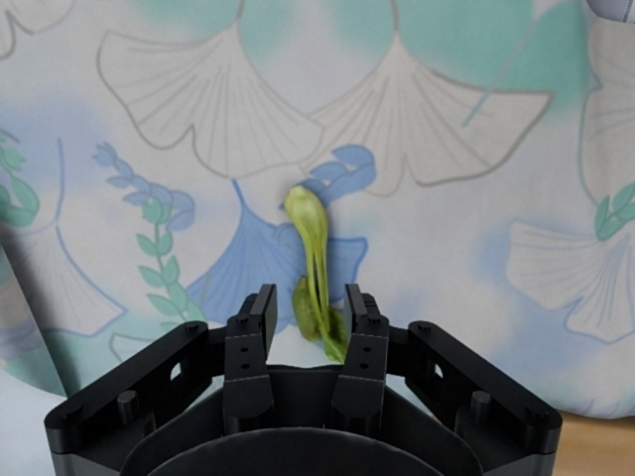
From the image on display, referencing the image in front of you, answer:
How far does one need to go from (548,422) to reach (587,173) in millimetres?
166

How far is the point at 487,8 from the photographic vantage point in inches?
7.53

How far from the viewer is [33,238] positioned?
0.246m

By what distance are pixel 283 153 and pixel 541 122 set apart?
14.4 cm

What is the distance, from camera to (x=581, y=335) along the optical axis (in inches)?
9.22

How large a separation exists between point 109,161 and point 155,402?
0.567ft

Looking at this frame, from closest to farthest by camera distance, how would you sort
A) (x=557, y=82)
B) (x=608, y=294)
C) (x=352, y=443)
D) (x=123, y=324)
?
(x=352, y=443), (x=557, y=82), (x=608, y=294), (x=123, y=324)

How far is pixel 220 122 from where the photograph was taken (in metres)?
0.222

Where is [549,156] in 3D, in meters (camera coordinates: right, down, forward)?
(0.127, -0.045, 0.200)

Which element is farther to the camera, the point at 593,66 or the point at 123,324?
the point at 123,324

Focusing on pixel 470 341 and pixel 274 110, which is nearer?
pixel 274 110

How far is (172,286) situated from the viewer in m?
0.250

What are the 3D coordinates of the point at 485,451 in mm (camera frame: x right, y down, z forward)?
(42, 54, 92)

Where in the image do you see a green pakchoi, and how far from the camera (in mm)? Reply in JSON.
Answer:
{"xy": [307, 207], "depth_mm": 219}

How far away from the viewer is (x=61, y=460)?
0.302ft

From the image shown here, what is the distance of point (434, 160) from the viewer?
8.72 inches

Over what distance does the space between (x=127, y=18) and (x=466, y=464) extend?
26.1 centimetres

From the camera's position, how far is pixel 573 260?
218 millimetres
